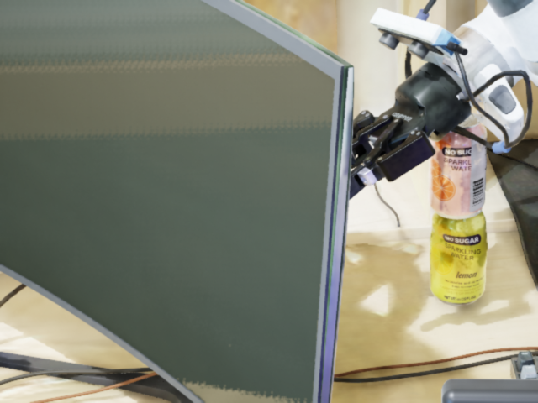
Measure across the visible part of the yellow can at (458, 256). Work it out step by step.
True size: about 6.9 cm
Endpoints: (429, 257), (486, 256)
Size in the image = sqrt((486 - 429)^2 + (257 - 256)^2) = 57 px
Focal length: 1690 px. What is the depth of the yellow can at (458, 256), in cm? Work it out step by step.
Depth = focal length * true size / size in the image = 1690 * 6.9 / 57 = 204.6 cm
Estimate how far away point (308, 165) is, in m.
1.397
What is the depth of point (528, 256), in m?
2.109
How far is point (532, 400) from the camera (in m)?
1.193
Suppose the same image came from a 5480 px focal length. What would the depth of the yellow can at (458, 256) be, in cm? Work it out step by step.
Depth = focal length * true size / size in the image = 5480 * 6.9 / 57 = 663.4 cm
